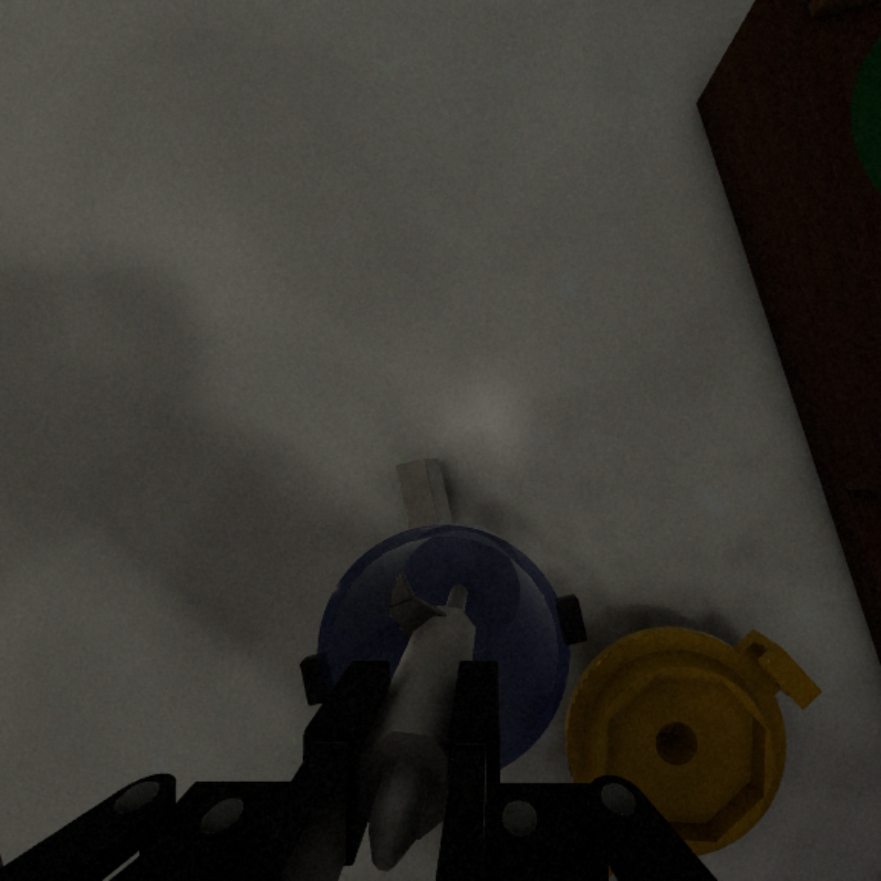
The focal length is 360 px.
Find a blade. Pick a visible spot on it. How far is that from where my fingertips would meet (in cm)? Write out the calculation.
Where the fingertips would meet: pixel (428, 700), depth ~ 6.6 cm
Blade: pixel (439, 633), depth ~ 7.5 cm
Forward = object depth - fingertip depth = 7.5 - 6.6 = 0.9 cm
Right of the fingertips ~ 0.1 cm
Down from the fingertips ~ -0.7 cm
Total distance = sqrt(forward**2 + right**2 + down**2) = sqrt(0.9**2 + 0.1**2 + (-0.7)**2) = 1.1 cm
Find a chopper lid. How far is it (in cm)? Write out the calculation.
Pixel: (693, 751)
Edges: (592, 662), (783, 776)
Size in the image = sqrt((783 - 592)**2 + (776 - 662)**2) = 222 px
True size ~ 6.9 cm
Distance = focal length * true size / size in the image = 360 * 6.9 / 222 = 11.2 cm
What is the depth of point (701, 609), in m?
0.143
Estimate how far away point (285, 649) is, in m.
0.142
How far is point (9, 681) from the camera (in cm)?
14.2
